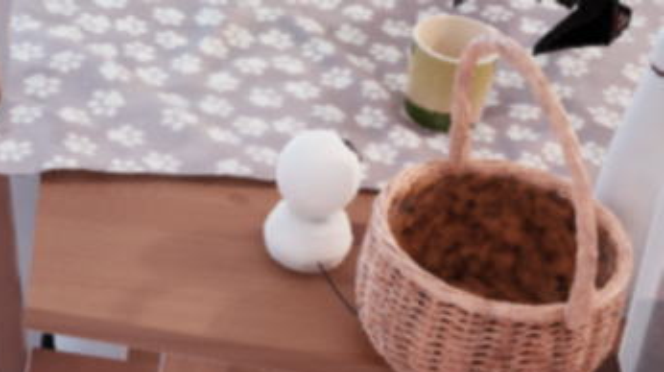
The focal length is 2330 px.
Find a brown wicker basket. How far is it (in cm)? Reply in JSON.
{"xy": [532, 302], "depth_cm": 187.7}
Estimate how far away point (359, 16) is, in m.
2.234
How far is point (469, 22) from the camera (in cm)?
210.0
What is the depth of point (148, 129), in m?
2.026
